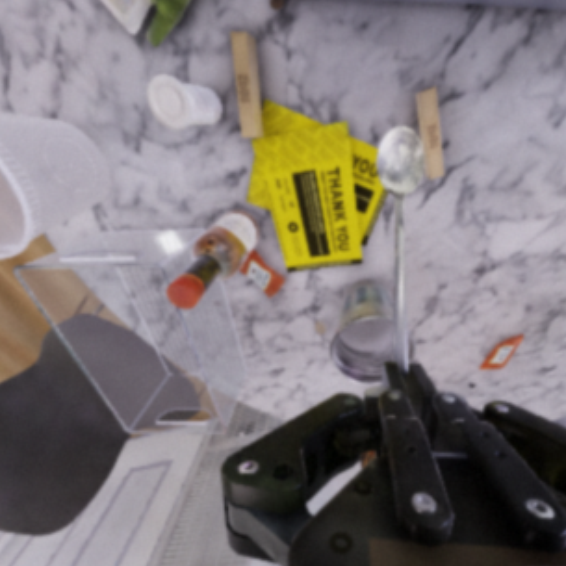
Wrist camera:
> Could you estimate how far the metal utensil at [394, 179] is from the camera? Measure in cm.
20.3 cm, roughly.
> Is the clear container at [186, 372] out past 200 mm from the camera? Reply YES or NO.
YES
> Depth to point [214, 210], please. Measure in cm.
42.4 cm.
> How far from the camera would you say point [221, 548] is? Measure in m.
Estimated at 0.866 m.
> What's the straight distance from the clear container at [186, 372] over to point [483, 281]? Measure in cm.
They're about 49.4 cm apart.
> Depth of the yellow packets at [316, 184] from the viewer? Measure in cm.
About 38.0 cm.
